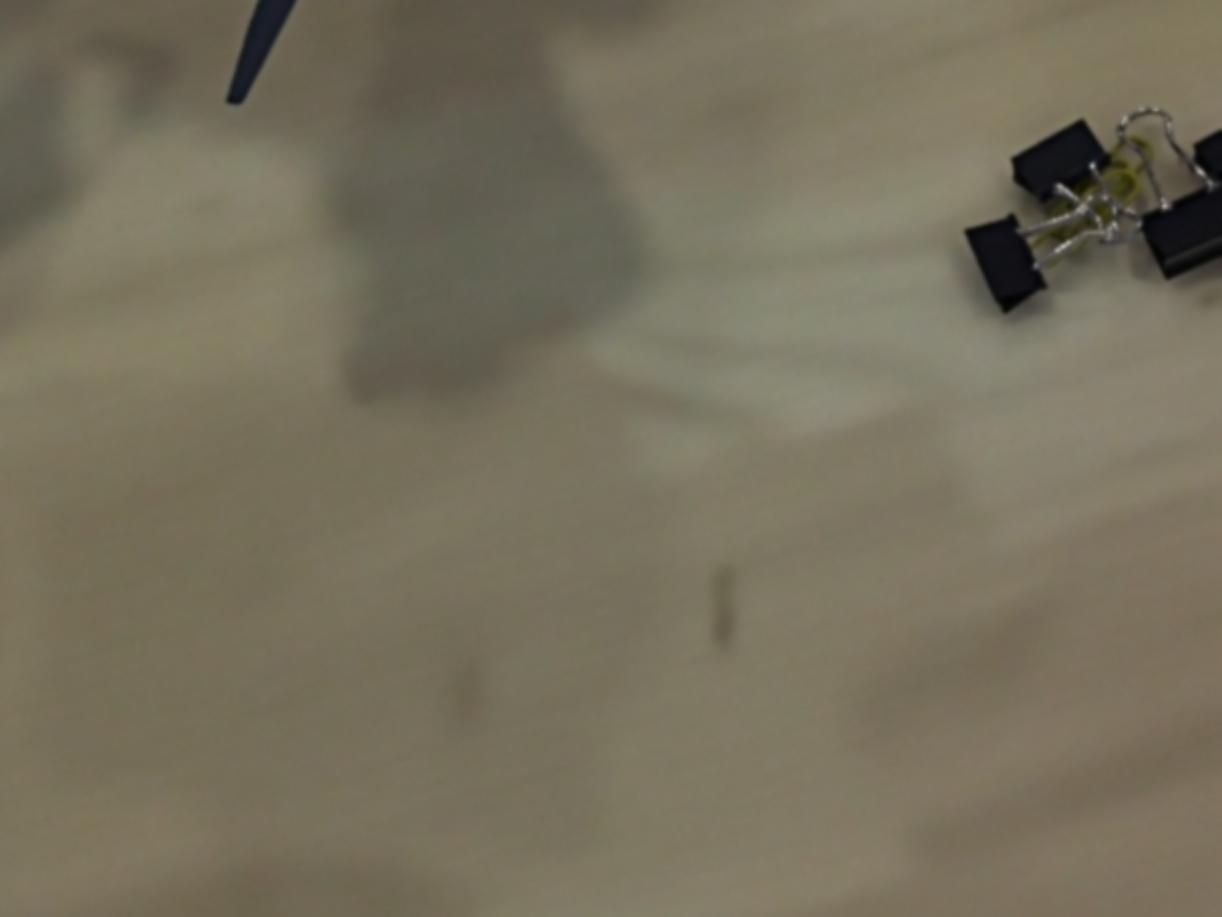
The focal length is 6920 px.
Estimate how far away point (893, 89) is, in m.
1.55
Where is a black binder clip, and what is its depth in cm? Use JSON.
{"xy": [1011, 288], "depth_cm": 151.3}
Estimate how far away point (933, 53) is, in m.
1.56
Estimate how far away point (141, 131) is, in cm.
155.0
